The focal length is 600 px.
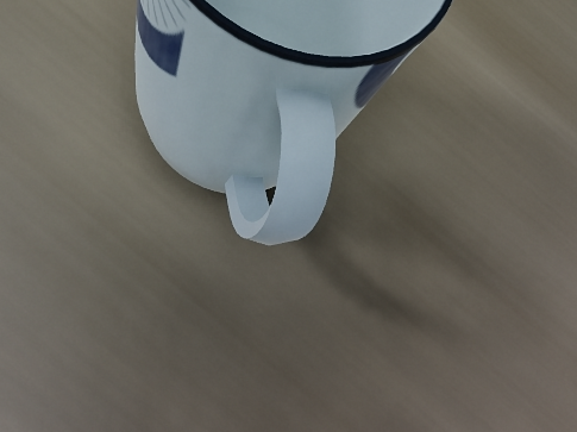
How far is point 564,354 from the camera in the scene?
242mm

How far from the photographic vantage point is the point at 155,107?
181 mm

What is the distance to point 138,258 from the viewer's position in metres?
0.202

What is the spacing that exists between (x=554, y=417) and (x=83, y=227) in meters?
0.188

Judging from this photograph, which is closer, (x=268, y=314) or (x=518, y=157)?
(x=268, y=314)

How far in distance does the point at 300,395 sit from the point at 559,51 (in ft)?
0.694

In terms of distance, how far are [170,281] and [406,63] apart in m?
0.142

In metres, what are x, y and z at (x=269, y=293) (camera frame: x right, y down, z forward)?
(-0.007, 0.027, 0.213)

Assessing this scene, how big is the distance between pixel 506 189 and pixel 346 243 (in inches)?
3.16

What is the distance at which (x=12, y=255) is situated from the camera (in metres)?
0.190

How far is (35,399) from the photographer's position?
178mm

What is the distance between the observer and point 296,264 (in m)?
0.219

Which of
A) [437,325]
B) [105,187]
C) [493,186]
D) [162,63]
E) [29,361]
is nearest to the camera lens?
[162,63]

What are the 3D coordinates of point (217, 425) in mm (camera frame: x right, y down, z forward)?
(-23, 68, 192)

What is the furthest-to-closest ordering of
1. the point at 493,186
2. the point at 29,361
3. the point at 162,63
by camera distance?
1. the point at 493,186
2. the point at 29,361
3. the point at 162,63

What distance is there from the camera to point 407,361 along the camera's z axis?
0.220m

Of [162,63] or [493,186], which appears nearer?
[162,63]

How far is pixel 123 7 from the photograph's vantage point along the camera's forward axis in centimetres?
23.3

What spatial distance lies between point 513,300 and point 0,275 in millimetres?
190

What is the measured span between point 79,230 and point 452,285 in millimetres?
141

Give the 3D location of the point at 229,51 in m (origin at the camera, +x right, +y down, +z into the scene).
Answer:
(-0.013, -0.037, 0.135)

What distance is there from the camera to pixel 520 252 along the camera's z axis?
0.252 metres
